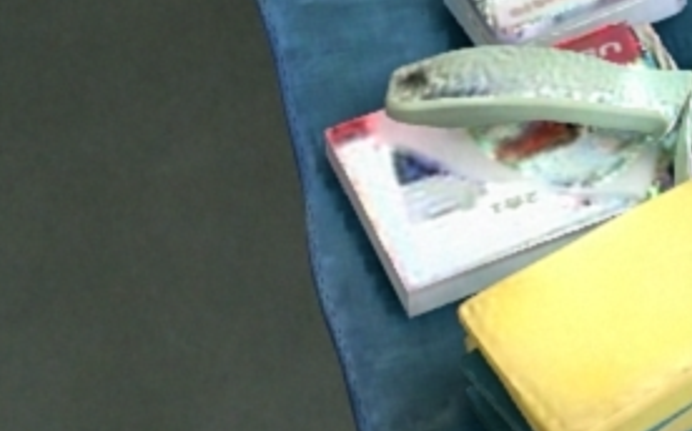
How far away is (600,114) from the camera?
1.08 metres

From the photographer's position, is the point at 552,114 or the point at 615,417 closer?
the point at 615,417

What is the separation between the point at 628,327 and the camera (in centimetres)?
100.2

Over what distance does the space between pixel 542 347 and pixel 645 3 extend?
0.21 metres

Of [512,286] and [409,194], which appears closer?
[512,286]

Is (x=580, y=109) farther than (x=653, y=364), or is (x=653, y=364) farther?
(x=580, y=109)

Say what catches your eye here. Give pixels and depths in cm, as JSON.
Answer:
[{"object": "yellow sponge", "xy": [680, 329], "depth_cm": 100.0}]

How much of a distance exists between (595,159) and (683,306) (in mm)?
113

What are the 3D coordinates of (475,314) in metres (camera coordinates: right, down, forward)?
(0.046, 0.035, 1.007)

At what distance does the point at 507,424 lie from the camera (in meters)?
1.05

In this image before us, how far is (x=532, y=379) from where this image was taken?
0.99 m

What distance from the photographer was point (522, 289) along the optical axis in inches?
39.90

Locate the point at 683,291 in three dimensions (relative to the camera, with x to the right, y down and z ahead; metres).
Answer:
(0.121, 0.027, 1.010)

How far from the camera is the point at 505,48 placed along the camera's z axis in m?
1.11

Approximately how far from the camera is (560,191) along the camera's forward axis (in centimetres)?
109.4

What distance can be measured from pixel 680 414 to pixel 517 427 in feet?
0.19

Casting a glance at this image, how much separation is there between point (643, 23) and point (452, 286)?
0.15 m

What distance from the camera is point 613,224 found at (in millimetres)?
1029
